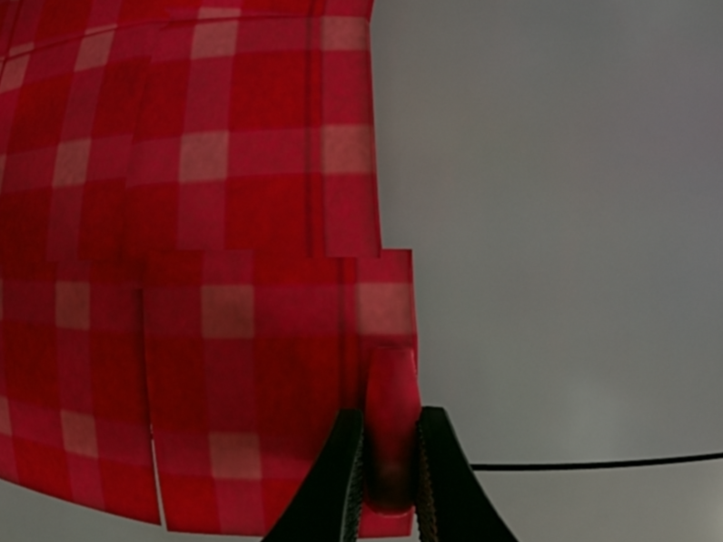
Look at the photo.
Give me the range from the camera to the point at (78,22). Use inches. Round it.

5

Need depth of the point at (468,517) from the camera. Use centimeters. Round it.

7

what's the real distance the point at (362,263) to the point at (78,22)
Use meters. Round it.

0.13

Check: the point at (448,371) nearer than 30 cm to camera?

Yes

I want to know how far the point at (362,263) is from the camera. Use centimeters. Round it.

12

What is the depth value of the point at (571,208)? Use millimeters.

177

